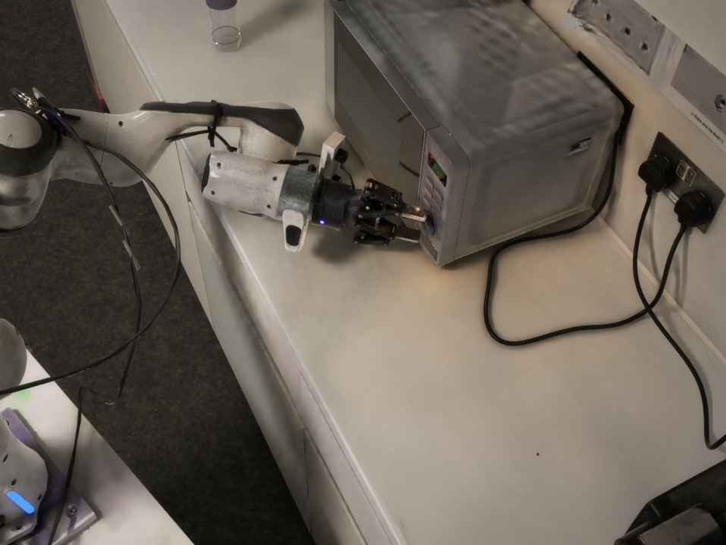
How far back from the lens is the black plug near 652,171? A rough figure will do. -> 1.3 meters
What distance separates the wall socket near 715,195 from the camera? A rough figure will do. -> 1.2 meters
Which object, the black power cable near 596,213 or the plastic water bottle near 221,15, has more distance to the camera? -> the plastic water bottle
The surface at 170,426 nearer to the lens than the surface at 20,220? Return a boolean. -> false
